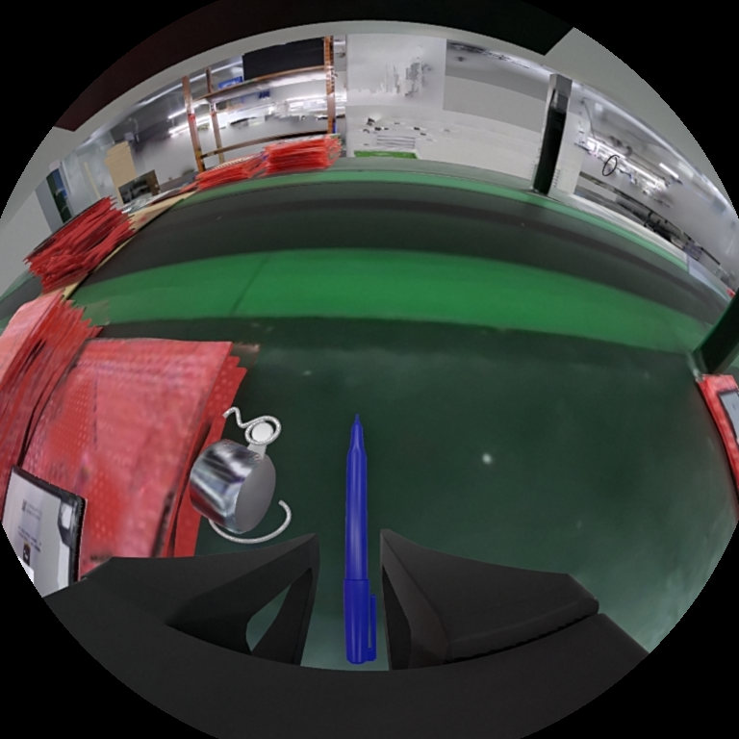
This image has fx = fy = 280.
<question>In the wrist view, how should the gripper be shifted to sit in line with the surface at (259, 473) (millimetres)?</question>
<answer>44 millimeters to the left / 18 millimeters up</answer>
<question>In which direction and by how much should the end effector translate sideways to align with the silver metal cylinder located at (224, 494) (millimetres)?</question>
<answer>53 millimeters to the left</answer>
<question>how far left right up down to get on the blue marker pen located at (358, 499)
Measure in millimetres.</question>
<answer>2 millimeters to the right / 3 millimeters up</answer>
